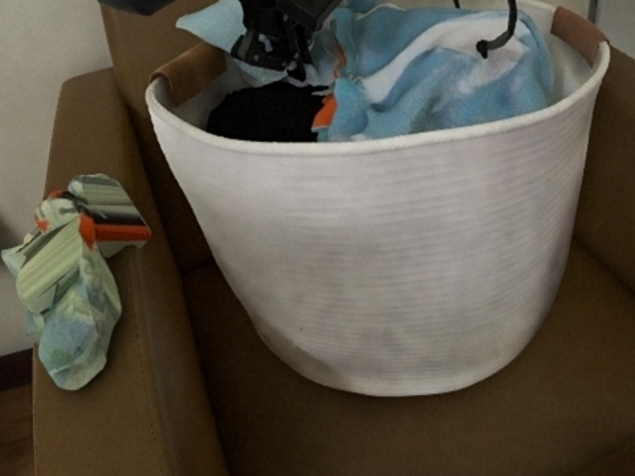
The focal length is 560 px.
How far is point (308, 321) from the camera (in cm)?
48.2
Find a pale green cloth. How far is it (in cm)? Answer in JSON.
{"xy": [70, 310], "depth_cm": 32.1}
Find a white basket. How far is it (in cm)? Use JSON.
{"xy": [463, 230], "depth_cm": 41.7}
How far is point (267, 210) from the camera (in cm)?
40.0
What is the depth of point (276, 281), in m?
0.457
